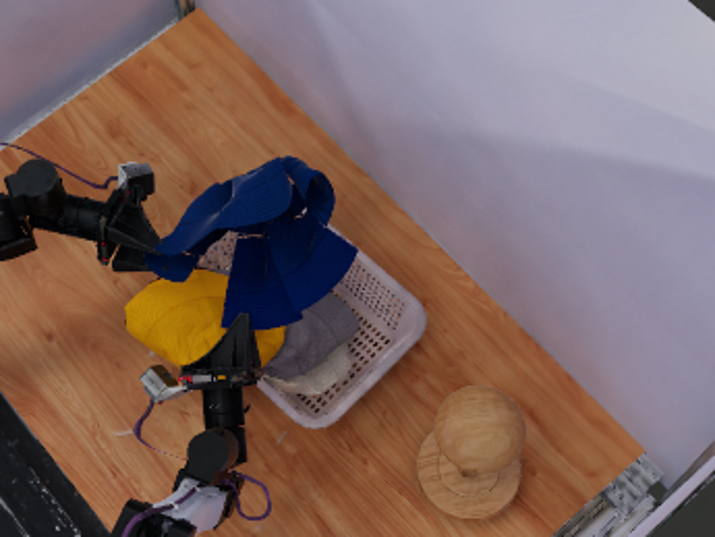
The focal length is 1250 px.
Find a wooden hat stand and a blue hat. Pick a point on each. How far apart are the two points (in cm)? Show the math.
Wooden hat stand: pixel (475, 450), depth ~ 169.0 cm
Blue hat: pixel (284, 266), depth ~ 166.9 cm
Gap across the image ~ 36.0 cm
Depth gap = 169.0 - 166.9 = 2.1 cm
Straight-line distance = sqrt(gap across the image**2 + depth gap**2) = sqrt(36.0**2 + 2.1**2) = 36.1 cm
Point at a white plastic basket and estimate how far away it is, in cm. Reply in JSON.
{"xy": [407, 334], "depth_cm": 192.9}
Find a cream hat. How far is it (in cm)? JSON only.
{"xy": [338, 363], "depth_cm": 194.3}
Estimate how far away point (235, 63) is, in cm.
223.7
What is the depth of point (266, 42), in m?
2.131
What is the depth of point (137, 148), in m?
2.182
